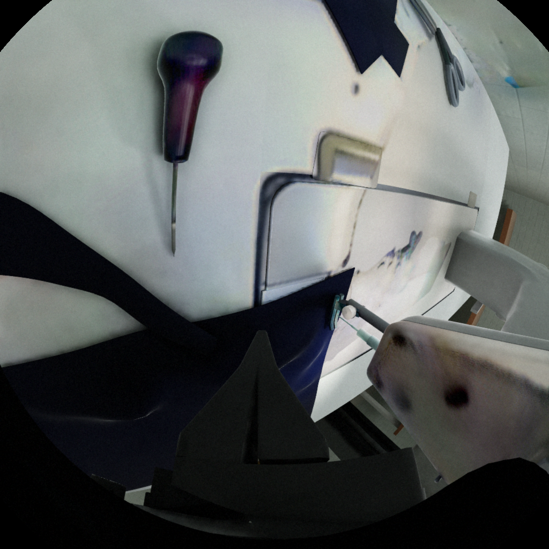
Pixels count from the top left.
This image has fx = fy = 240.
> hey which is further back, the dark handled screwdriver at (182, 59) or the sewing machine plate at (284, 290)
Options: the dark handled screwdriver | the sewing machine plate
the sewing machine plate
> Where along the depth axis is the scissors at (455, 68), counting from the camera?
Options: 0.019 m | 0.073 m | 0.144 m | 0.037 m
0.144 m
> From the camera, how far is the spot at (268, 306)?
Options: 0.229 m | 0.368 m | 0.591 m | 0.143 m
0.143 m
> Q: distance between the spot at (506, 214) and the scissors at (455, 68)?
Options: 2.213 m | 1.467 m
1.467 m
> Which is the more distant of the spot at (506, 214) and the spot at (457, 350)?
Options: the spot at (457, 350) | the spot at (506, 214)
the spot at (506, 214)
